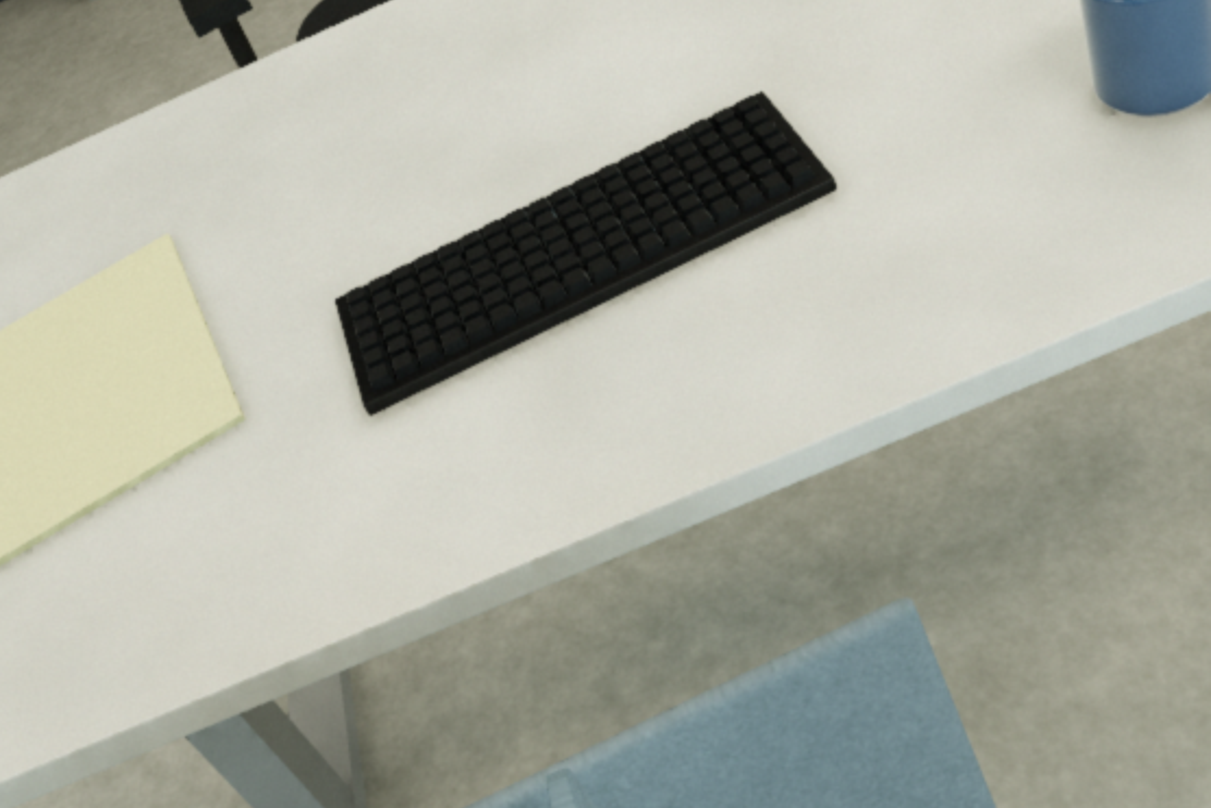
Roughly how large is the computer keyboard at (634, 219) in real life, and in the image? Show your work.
True size ≈ 35.5 cm
Edge pixels: (351, 357), (801, 139)
Size in the image = sqrt((801 - 351)^2 + (357 - 139)^2) = 500 px
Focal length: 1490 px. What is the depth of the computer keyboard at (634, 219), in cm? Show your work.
Depth = focal length * true size / size in the image = 1490 * 35.5 / 500 = 105.8 cm
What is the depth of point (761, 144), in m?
1.07
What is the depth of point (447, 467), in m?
0.98
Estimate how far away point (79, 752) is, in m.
0.92
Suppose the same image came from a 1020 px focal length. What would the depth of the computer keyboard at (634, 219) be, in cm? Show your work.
Depth = focal length * true size / size in the image = 1020 * 35.5 / 500 = 72.4 cm
